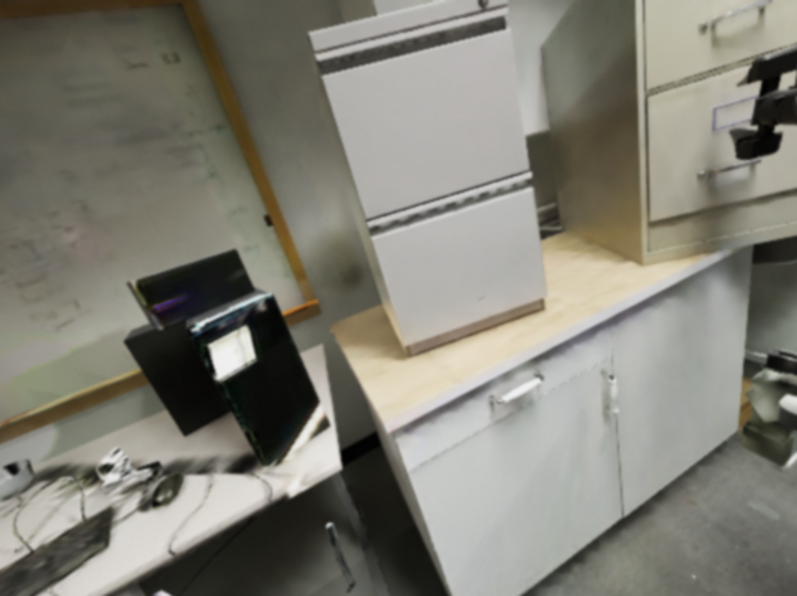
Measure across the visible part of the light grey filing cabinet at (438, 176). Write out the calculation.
Physical size ≈ 42.1 cm
Opposite edges: (347, 192), (527, 161)
Size in pixels = √((527 − 347)² + (192 − 161)²) = 183 px
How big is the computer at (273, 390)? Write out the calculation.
Physical size ≈ 41.0 cm
Opposite edges: (225, 304), (303, 444)
Size in pixels = √((303 − 225)² + (444 − 304)²) = 160 px
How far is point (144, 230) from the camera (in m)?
1.14
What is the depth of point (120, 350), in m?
1.19
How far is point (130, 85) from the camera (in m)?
1.05
